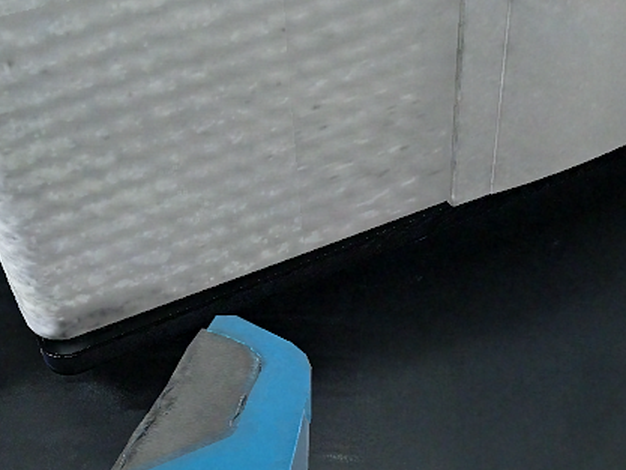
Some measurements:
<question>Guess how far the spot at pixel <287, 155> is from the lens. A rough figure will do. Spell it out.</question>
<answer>twenty-six centimetres</answer>
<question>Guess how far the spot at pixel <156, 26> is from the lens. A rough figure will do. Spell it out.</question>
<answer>twenty-two centimetres</answer>
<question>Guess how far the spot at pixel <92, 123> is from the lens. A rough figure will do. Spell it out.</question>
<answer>twenty-three centimetres</answer>
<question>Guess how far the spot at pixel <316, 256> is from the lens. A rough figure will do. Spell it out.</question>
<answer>thirty-two centimetres</answer>
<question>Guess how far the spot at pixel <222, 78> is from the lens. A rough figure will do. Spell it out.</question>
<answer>twenty-four centimetres</answer>
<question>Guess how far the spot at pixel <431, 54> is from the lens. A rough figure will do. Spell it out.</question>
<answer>twenty-six centimetres</answer>
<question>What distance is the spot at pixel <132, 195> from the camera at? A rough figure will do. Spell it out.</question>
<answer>twenty-five centimetres</answer>
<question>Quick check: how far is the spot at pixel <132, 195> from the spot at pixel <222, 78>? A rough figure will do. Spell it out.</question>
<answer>four centimetres</answer>
